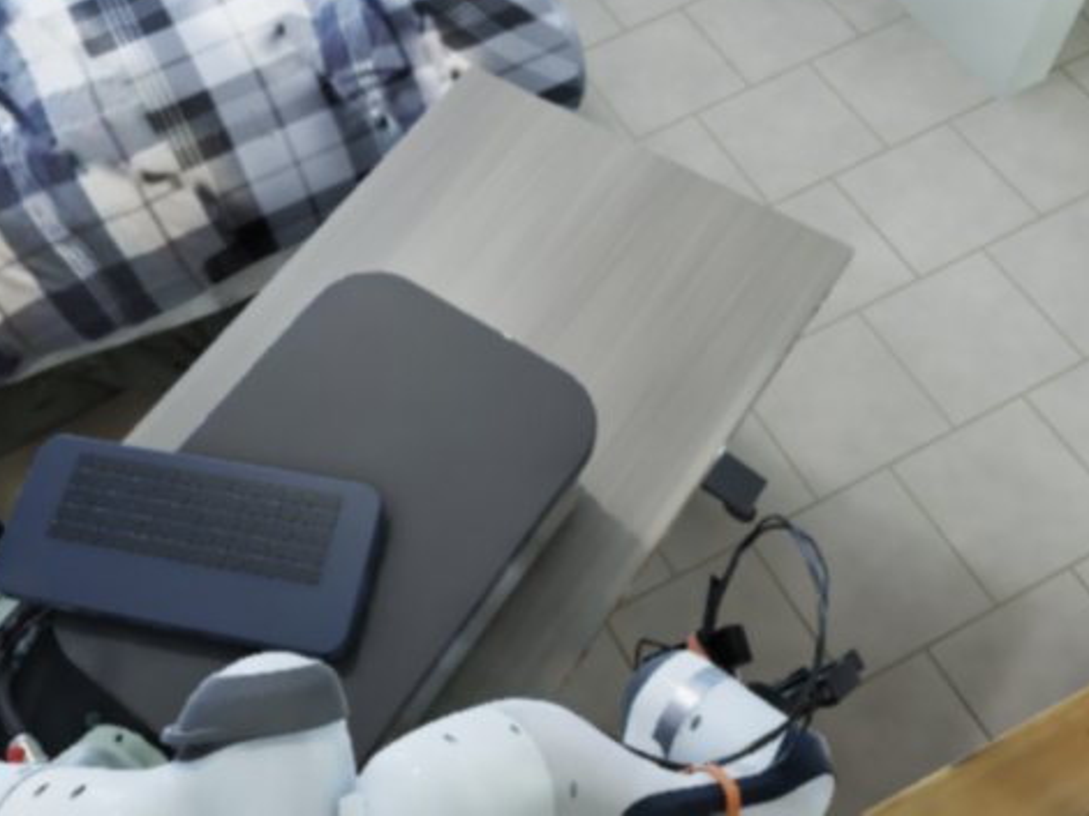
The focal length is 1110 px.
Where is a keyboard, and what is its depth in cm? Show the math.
Position in the image: (95, 544)
Endpoints: (13, 508), (369, 577)
Size in the image = sqrt((369 - 13)^2 + (577 - 508)^2) = 363 px
Physical size: about 37.2 cm
Distance = focal length * physical size / size in the image = 1110 * 37.2 / 363 = 113.8 cm
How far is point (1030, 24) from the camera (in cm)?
224.1
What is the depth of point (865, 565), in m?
1.945
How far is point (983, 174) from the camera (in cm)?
232.8
